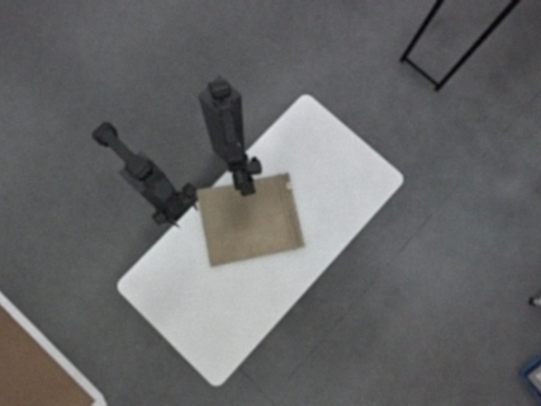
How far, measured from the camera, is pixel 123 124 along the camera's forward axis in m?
2.900

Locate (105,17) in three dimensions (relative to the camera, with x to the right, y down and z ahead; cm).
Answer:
(-108.4, -122.1, 304.4)

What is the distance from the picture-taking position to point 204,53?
9.917 ft

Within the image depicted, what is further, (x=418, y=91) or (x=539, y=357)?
(x=418, y=91)

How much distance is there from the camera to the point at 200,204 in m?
2.001

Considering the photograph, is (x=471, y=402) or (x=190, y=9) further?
(x=190, y=9)

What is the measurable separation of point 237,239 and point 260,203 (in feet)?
0.598

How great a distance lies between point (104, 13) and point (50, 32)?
37.2 cm

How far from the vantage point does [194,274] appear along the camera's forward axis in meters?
1.951

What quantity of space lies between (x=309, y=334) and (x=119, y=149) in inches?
64.16

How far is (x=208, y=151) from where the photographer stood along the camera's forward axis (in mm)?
2891

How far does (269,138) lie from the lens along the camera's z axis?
2086 millimetres

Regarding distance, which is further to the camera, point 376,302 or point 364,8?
point 364,8

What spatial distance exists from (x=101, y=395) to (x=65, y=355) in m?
0.305

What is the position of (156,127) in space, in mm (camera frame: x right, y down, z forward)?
(-715, -472, 2907)

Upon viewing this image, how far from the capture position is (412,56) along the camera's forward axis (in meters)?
3.086

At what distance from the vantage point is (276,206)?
2.014 meters
